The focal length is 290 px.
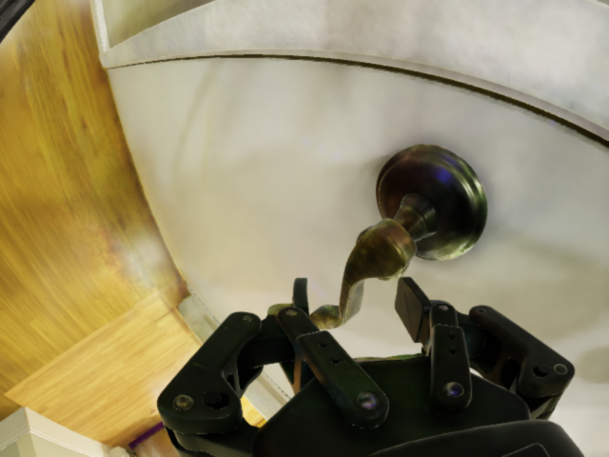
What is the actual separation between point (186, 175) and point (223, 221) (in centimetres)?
11.3

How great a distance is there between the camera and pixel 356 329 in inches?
11.01

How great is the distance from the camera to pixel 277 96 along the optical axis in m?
0.195

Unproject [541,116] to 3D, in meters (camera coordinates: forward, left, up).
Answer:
(0.084, -0.095, 0.045)

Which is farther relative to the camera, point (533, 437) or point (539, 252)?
point (539, 252)

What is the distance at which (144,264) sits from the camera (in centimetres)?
103.3

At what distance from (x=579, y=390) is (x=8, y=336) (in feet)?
4.716

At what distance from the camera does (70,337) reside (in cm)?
87.0

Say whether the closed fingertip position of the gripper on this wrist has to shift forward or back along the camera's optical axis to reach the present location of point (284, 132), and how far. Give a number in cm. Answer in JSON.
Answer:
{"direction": "forward", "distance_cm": 4.4}

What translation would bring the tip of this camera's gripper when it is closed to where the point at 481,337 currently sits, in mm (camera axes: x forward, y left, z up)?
(-58, -50, -13)

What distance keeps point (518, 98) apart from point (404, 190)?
0.071 m

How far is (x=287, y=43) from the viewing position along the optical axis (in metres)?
0.149

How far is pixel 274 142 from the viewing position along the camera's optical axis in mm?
226

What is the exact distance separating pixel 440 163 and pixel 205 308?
3.794 ft

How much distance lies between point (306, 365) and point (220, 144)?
26.5 centimetres

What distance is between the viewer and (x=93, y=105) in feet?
2.147

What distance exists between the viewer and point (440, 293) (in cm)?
17.3

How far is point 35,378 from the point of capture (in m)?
0.764

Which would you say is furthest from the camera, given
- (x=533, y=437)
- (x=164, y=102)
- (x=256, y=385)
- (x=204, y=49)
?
(x=256, y=385)

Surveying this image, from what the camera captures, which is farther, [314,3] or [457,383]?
[314,3]

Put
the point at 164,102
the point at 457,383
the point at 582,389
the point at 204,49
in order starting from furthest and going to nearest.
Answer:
the point at 164,102 → the point at 204,49 → the point at 582,389 → the point at 457,383

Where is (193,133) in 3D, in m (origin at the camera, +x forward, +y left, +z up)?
(0.341, 0.141, 0.121)

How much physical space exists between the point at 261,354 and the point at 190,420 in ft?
0.165

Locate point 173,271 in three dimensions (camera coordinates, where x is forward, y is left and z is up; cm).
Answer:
(115.9, 56.2, -18.6)

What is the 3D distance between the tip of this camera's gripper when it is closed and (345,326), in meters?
0.143

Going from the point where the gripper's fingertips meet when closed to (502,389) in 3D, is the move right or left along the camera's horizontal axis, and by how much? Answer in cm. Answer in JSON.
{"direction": "right", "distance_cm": 3.4}

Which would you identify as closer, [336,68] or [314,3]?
[314,3]
